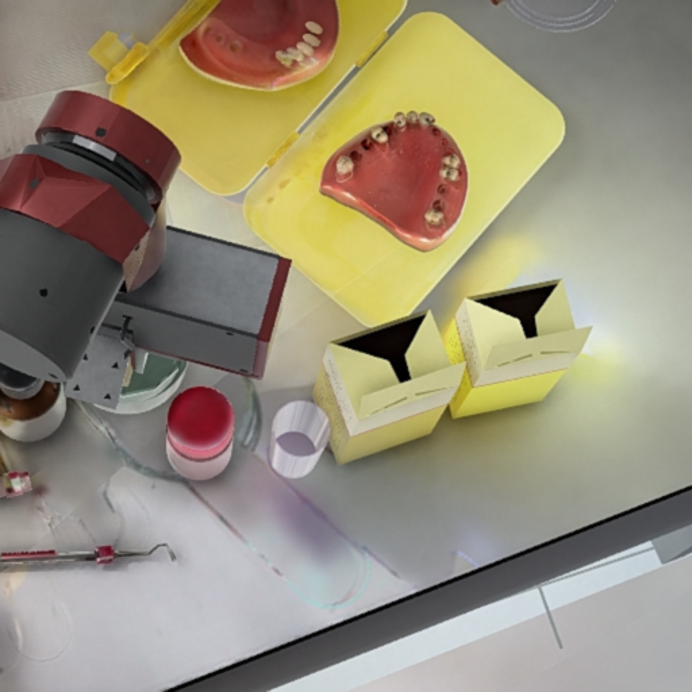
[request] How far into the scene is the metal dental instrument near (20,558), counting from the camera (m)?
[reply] Approximately 1.112 m
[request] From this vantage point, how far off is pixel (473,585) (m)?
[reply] Approximately 1.301 m
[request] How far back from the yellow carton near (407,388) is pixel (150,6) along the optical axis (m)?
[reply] Approximately 0.190 m
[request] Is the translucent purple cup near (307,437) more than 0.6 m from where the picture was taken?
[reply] Yep
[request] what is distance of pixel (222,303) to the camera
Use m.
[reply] Approximately 0.964 m
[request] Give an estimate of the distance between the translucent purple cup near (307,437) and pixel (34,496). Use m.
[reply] Approximately 0.154 m
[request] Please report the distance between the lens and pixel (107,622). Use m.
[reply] Approximately 1.116 m
